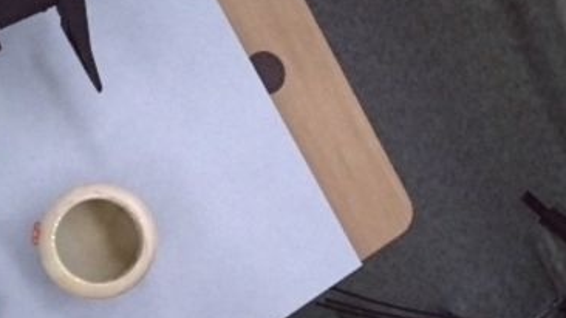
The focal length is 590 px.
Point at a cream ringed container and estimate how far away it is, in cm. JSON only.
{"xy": [99, 246], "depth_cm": 60.2}
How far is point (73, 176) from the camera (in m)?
0.597
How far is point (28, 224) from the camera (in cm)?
58.6
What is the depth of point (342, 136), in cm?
69.9
